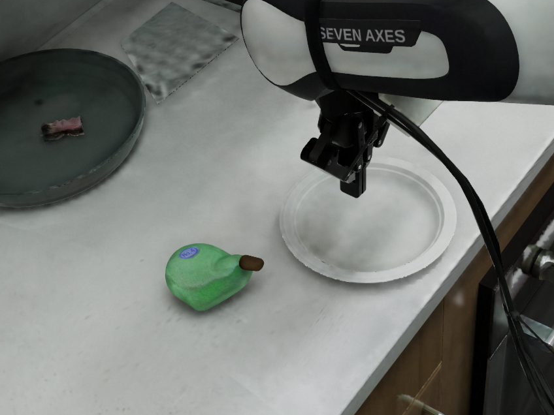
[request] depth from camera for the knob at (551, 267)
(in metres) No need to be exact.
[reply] 1.22
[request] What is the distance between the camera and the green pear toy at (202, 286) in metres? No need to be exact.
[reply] 0.94
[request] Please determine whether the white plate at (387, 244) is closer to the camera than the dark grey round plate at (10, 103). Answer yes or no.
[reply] yes
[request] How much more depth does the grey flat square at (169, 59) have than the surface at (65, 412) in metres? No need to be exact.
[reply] 0.36
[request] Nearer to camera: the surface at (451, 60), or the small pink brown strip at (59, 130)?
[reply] surface at (451, 60)
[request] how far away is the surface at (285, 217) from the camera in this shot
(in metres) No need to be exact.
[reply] 1.03
